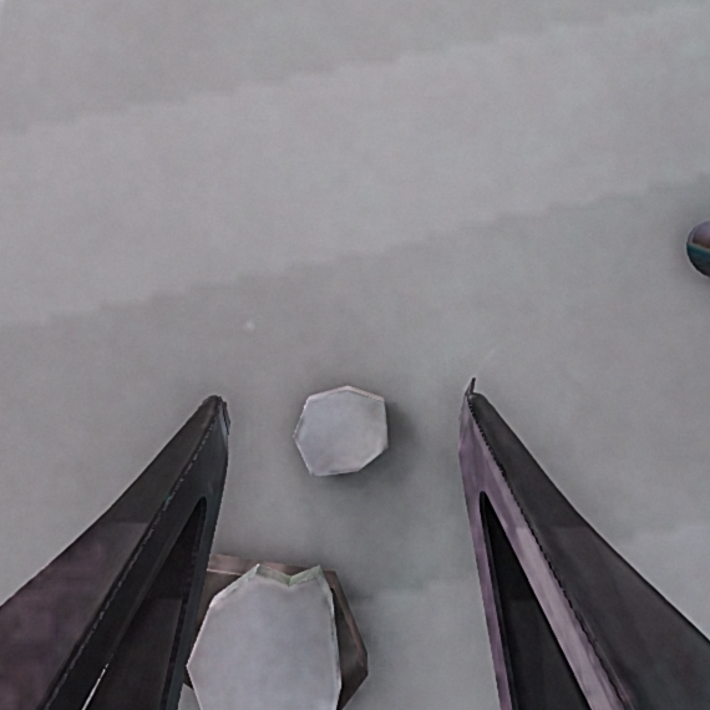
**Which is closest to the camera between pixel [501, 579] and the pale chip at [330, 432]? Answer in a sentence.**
Pixel [501, 579] is nearer the lens.

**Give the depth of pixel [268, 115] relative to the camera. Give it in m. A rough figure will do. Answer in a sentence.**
The depth is 0.11 metres.

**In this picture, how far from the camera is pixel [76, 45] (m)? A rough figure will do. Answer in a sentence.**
The depth is 0.11 metres.

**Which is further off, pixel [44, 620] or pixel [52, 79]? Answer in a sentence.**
Pixel [52, 79] is the more distant one.

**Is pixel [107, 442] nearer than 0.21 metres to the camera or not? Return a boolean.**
True

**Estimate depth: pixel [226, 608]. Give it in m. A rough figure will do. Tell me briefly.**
Depth: 0.12 metres.

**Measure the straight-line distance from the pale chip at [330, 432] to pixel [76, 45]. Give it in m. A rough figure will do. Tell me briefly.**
Roughly 0.14 metres in a straight line.

